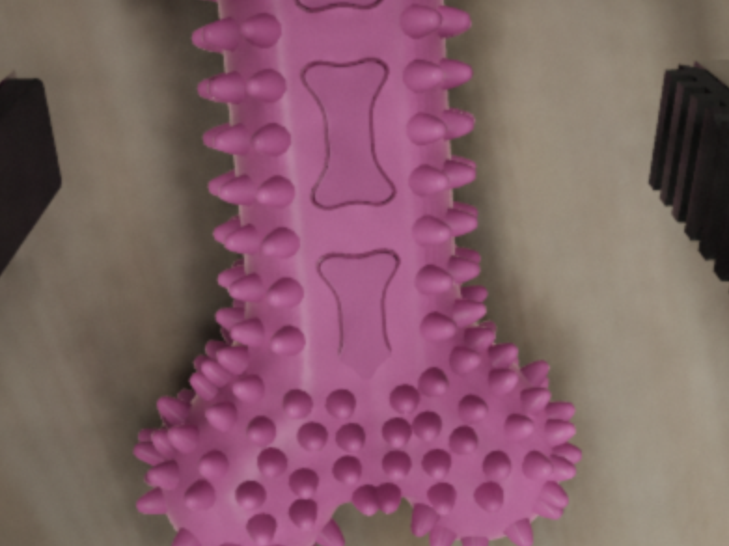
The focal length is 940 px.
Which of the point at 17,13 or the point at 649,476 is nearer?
the point at 17,13

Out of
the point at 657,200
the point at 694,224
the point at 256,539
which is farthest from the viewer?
the point at 657,200

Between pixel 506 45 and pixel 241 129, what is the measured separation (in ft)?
0.15

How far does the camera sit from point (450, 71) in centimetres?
11.4

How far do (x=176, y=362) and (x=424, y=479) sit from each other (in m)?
0.04

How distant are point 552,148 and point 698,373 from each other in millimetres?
45

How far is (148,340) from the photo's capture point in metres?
0.14

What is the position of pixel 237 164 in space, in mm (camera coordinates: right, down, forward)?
(-16, -13, 118)

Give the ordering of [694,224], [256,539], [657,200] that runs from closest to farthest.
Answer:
[694,224]
[256,539]
[657,200]

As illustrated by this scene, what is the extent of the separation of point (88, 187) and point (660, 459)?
101 mm

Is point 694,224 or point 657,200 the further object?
point 657,200

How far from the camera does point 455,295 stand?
0.12 meters

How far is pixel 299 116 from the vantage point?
0.361 feet

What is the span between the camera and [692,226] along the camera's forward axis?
8.6cm

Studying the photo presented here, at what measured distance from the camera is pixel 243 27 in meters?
0.10

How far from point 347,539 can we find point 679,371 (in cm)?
6.1

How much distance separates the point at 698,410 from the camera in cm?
15.3

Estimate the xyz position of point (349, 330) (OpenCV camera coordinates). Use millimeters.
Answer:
(-2, 7, 115)

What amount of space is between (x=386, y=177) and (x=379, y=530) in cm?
6.6

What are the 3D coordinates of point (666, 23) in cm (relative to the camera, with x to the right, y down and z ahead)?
(4.5, -3.7, 14.0)

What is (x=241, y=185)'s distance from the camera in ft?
0.38

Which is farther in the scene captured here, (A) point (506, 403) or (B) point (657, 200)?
(B) point (657, 200)

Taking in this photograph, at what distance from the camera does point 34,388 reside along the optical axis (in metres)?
0.14
